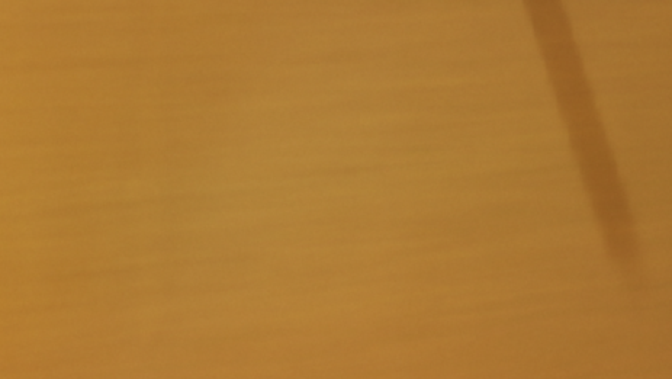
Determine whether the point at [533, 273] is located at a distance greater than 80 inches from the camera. nope
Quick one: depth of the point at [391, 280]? 35.6 inches
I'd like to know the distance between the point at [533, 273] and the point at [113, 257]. 5.1 inches
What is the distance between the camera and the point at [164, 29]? 33.5 inches
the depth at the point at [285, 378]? 34.7 inches
